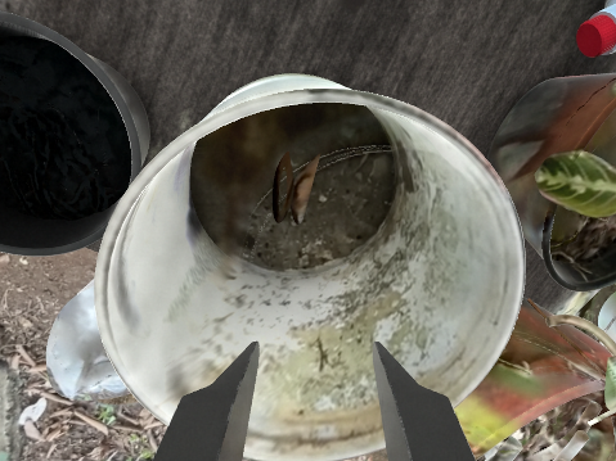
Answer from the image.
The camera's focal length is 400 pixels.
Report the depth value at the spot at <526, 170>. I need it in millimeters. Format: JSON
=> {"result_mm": 313}
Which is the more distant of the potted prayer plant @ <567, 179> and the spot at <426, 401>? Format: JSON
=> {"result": "potted prayer plant @ <567, 179>"}
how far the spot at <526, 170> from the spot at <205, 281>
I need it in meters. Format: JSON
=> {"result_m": 0.263}
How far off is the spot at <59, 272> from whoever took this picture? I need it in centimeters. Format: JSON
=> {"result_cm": 113.3}
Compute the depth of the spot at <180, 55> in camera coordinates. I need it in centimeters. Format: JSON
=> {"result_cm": 31.2}
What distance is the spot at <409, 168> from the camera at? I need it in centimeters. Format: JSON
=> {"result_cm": 30.3}
